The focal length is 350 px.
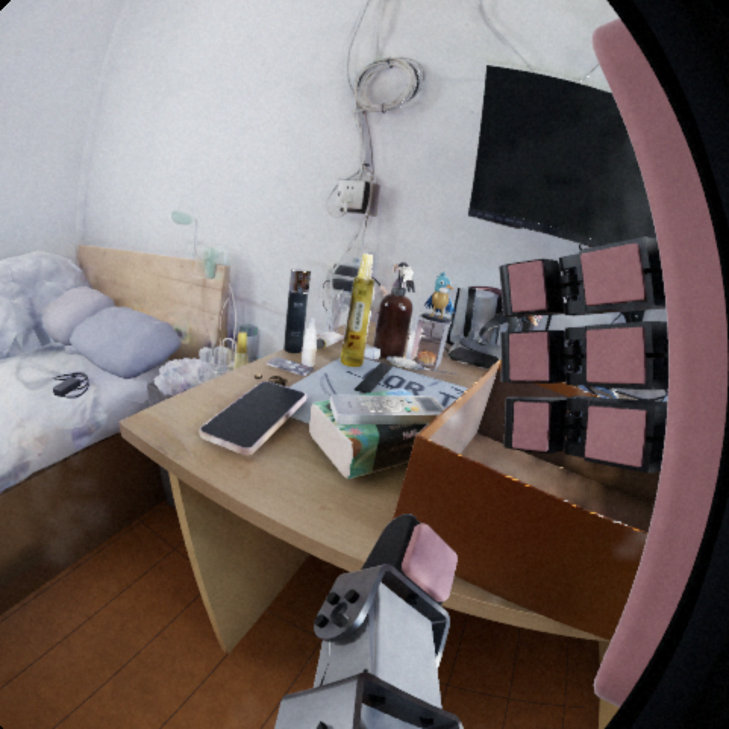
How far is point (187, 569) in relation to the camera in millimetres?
884

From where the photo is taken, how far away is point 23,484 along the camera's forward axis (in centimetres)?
57.1

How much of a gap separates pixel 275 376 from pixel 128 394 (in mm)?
701

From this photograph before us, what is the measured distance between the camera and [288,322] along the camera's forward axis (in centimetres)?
68.5

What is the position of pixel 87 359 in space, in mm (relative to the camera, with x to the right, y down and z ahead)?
(-1099, -21, 1082)

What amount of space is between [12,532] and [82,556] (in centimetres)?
30.0

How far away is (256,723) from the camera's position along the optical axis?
485 mm

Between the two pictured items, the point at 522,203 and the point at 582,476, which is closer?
the point at 582,476

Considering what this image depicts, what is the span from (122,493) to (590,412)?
1282 millimetres

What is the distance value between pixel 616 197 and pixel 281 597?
133.6 cm

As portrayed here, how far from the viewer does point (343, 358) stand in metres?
0.674

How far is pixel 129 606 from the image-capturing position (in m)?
0.684

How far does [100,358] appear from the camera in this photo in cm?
102.1

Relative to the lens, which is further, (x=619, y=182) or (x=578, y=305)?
(x=619, y=182)

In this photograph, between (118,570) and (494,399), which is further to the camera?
(118,570)

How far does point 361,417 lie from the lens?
370 millimetres

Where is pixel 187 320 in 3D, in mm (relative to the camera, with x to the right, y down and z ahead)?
(-733, -184, 1313)

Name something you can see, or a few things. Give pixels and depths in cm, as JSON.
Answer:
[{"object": "black router", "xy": [476, 356], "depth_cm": 80.5}, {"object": "brown bottle", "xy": [397, 303], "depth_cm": 71.7}, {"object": "dark lotion bottle", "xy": [296, 320], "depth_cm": 68.1}, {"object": "green tissue pack", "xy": [384, 441], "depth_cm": 36.1}, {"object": "black smartphone", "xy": [259, 411], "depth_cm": 44.7}, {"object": "tall yellow bottle", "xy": [358, 328], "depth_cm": 64.7}]
